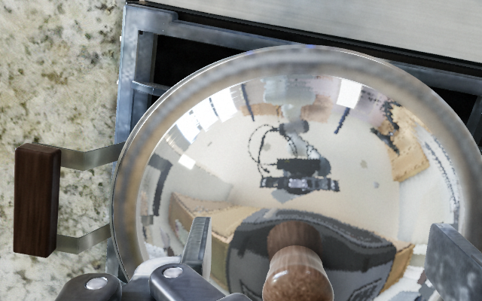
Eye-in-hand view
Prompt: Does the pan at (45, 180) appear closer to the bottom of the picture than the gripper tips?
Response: No.

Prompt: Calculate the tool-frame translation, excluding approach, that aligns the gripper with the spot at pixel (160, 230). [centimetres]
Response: To center the spot at pixel (160, 230) on the tool axis, the gripper moves 8.5 centimetres left and 5.3 centimetres down.

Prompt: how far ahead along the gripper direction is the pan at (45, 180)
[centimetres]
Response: About 9.6 centimetres.

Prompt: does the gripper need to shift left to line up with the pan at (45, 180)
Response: yes

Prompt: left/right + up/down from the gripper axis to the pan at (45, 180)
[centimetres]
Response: To line the gripper up with the pan at (45, 180) in its own frame, it should move 15.4 centimetres left and 1.2 centimetres down.

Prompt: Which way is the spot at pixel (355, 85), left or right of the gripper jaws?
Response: From what I can see, right.

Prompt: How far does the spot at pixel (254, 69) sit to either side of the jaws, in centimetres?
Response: 2.2 centimetres left to line up with the spot at pixel (254, 69).

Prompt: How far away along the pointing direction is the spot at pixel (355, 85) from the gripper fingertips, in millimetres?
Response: 107 millimetres.

